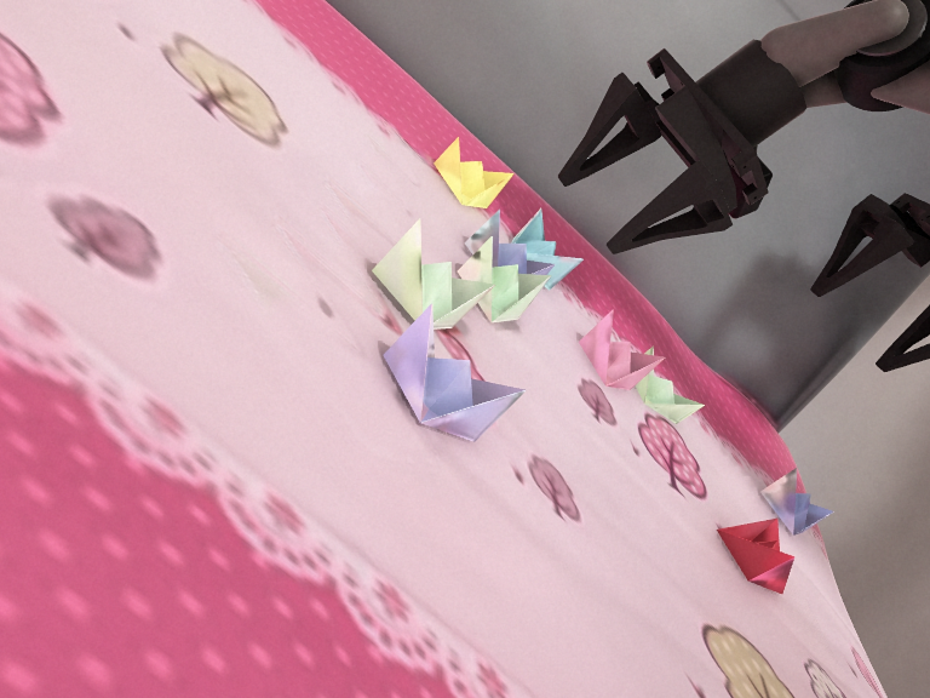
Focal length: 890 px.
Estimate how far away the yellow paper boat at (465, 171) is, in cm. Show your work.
Physical size ≈ 4.9 cm
Opposite edges: (443, 153), (496, 195)
Apparent size = √((496 - 443)² + (195 - 153)²) = 68 px
Depth = focal length · physical size / apparent size = 890 · 4.9 / 68 = 64.1 cm
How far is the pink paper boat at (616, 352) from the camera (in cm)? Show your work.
Physical size ≈ 4.8 cm
Opposite edges: (593, 327), (642, 379)
Apparent size = √((642 - 593)² + (379 - 327)²) = 71 px
Depth = focal length · physical size / apparent size = 890 · 4.8 / 71 = 60.2 cm
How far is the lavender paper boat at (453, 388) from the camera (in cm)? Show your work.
Physical size ≈ 5.2 cm
Opposite edges: (399, 338), (492, 424)
Apparent size = √((492 - 399)² + (424 - 338)²) = 127 px
Depth = focal length · physical size / apparent size = 890 · 5.2 / 127 = 36.4 cm
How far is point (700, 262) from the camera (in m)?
0.791
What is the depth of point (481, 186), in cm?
62.2
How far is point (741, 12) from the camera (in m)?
0.767
